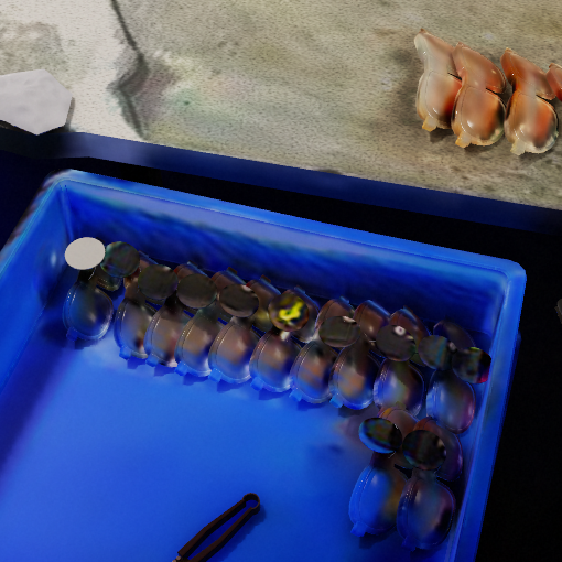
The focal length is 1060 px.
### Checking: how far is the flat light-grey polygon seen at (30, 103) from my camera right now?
91.7 cm

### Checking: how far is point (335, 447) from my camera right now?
83.9 cm

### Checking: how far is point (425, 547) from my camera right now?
77.7 cm

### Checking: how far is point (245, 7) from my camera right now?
101.5 cm

